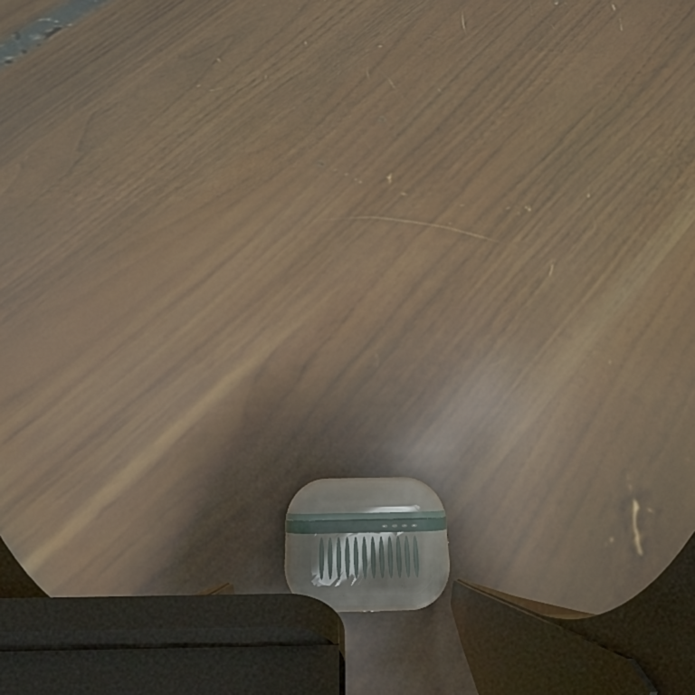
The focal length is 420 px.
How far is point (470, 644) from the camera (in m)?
0.126
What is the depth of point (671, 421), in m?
0.184
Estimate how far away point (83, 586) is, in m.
0.162
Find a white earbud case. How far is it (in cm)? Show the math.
Pixel: (402, 544)
Edge pixels: (285, 546), (448, 543)
Apparent size = √((448 - 285)² + (546 - 543)²) = 163 px
True size ≈ 5.9 cm
Depth = focal length × true size / apparent size = 420 × 5.9 / 163 = 15.2 cm
